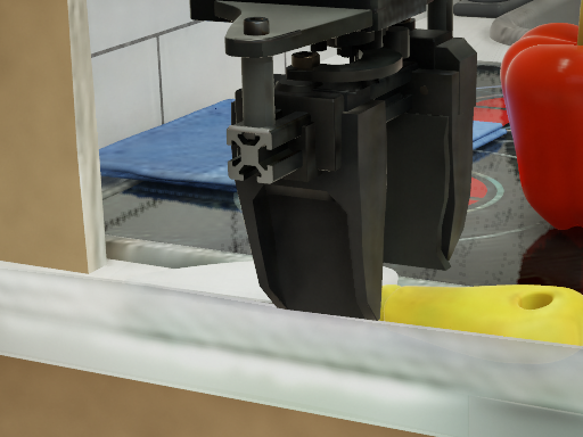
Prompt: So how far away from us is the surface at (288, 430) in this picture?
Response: Around 40.5 centimetres.

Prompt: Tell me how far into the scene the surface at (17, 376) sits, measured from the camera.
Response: Around 44.5 centimetres.

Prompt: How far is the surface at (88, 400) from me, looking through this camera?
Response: Around 43.5 centimetres.

